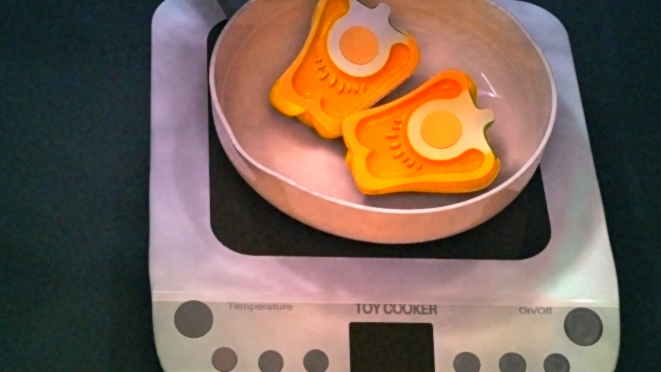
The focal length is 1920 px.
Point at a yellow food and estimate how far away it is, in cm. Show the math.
Location: (365, 68)
Edge pixels: (316, 131), (384, 3)
Size in the image = √((384 − 316)² + (131 − 3)²) = 145 px
Real size ≈ 5.3 cm
Distance from the camera = focal length × real size / size in the image = 1920 × 5.3 / 145 = 70.2 cm
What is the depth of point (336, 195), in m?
0.643
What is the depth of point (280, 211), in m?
0.640
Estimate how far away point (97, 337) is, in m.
0.639
